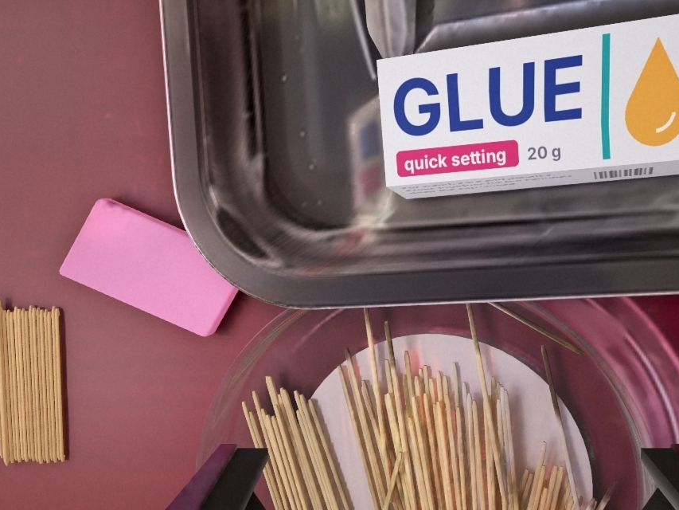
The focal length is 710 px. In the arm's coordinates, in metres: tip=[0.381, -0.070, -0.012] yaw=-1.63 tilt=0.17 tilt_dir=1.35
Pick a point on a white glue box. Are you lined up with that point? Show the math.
White glue box: pixel (647, 92)
Spot straight below the gripper: (462, 411)
Offset right in the image: about 0.051 m
Offset up in the image: about 0.099 m
Image right, in the arm's axes = (cos(yaw), sin(yaw)) = (cos(-1.63), sin(-1.63)) = (-0.059, -0.998)
Image up, in the arm's axes = (-sin(yaw), cos(yaw)) = (0.998, -0.059)
Move = offset right * image right + offset up * image up = 0.051 * (-0.059, -0.998) + 0.099 * (0.998, -0.059) = (0.096, -0.057) m
Target = tip + move = (0.381, -0.070) + (0.096, -0.057) = (0.477, -0.127) m
Length of the move = sqrt(0.096^2 + (-0.057)^2) = 0.112 m
Lined up (within 0.02 m)? 0.112 >= 0.02, so no
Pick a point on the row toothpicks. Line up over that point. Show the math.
Row toothpicks: pixel (33, 355)
Spot straight below the gripper: (462, 411)
Offset right in the image: about -0.156 m
Offset up in the image: about 0.013 m
Image right, in the arm's axes = (cos(yaw), sin(yaw)) = (cos(-1.63), sin(-1.63)) = (-0.059, -0.998)
Image up, in the arm's axes = (-sin(yaw), cos(yaw)) = (0.998, -0.059)
Move = offset right * image right + offset up * image up = -0.156 * (-0.059, -0.998) + 0.013 * (0.998, -0.059) = (0.022, 0.155) m
Target = tip + move = (0.381, -0.070) + (0.022, 0.155) = (0.403, 0.085) m
Length of the move = sqrt(0.022^2 + 0.155^2) = 0.157 m
Lined up before the move (within 0.02 m)? 0.157 >= 0.02, so no
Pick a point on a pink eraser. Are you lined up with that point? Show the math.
Pink eraser: pixel (156, 268)
Spot straight below the gripper: (462, 411)
Offset right in the image: about -0.105 m
Offset up in the image: about 0.046 m
Image right, in the arm's axes = (cos(yaw), sin(yaw)) = (cos(-1.63), sin(-1.63)) = (-0.059, -0.998)
Image up, in the arm's axes = (-sin(yaw), cos(yaw)) = (0.998, -0.059)
Move = offset right * image right + offset up * image up = -0.105 * (-0.059, -0.998) + 0.046 * (0.998, -0.059) = (0.052, 0.102) m
Target = tip + move = (0.381, -0.070) + (0.052, 0.102) = (0.433, 0.032) m
Length of the move = sqrt(0.052^2 + 0.102^2) = 0.114 m
Lined up (within 0.02 m)? 0.114 >= 0.02, so no
